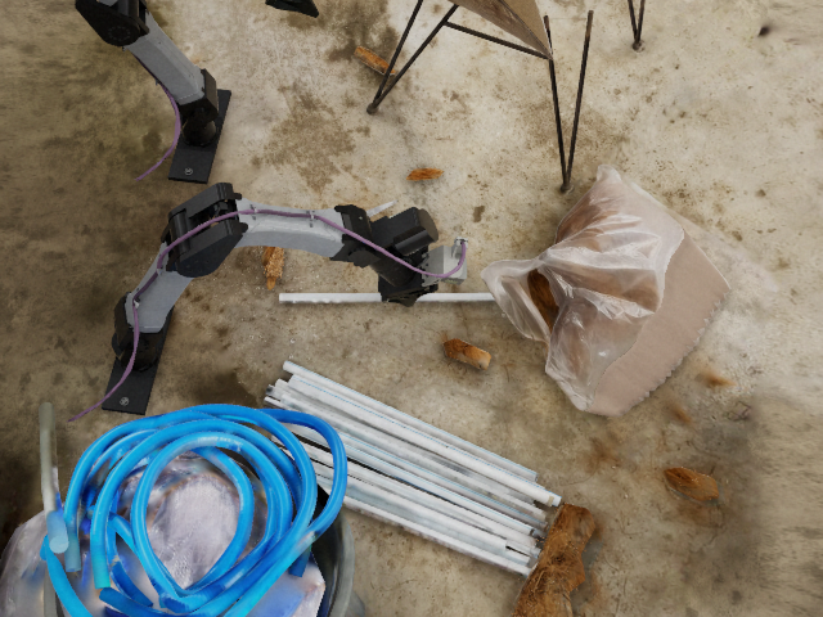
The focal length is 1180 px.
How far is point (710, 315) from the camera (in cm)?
202.7
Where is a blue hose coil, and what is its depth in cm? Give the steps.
Pixel: (224, 588)
Opposite edges: (64, 510), (339, 510)
Apparent size = 339 - 64 = 275 px
True size: about 38.6 cm
Distance from the camera = focal length * true size / apparent size = 1180 * 38.6 / 275 = 165.6 cm
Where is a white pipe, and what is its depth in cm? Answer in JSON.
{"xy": [293, 298], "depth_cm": 206.1}
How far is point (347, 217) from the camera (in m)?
1.81
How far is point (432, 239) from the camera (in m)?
1.86
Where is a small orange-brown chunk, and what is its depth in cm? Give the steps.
Pixel: (704, 490)
Opposite edges: (662, 472), (718, 492)
Apparent size = sqrt((718 - 662)^2 + (492 - 472)^2) = 59 px
True size: about 9.3 cm
Distance from the camera = focal length * true size / apparent size = 1180 * 9.3 / 59 = 186.0 cm
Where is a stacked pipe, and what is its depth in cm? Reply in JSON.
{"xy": [273, 391], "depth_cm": 197.9}
